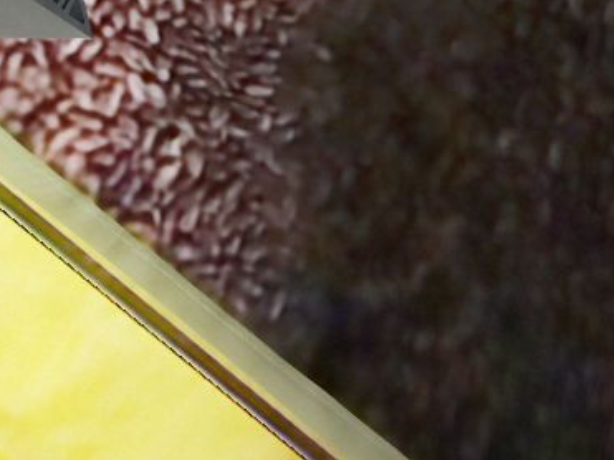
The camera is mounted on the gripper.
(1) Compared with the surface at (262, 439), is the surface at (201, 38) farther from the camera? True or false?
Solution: true
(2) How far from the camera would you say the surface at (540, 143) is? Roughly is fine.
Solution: ~40 cm
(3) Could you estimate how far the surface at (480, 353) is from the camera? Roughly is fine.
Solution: ~40 cm
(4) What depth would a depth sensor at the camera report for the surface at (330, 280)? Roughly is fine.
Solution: ~38 cm
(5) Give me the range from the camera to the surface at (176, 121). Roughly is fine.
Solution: ~38 cm
